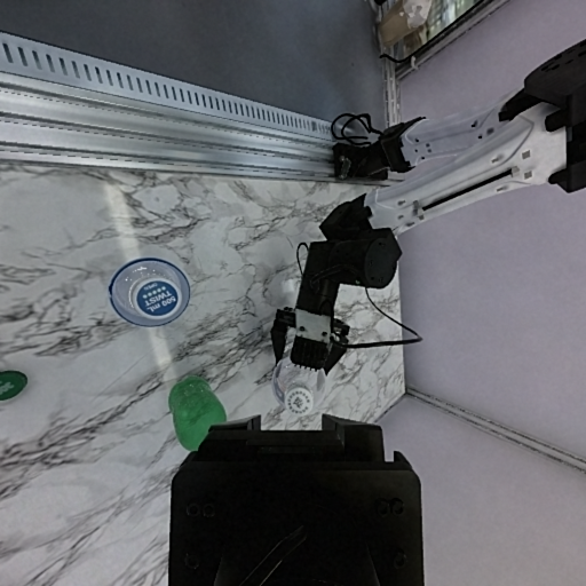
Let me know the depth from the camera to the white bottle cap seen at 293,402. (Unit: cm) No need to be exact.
22cm
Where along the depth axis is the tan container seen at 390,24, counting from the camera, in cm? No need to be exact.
56cm
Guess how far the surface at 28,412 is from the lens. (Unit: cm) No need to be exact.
26cm
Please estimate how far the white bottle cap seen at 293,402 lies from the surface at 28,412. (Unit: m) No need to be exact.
0.32m
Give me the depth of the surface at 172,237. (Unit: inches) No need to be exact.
13in
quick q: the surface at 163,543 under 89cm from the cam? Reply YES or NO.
YES
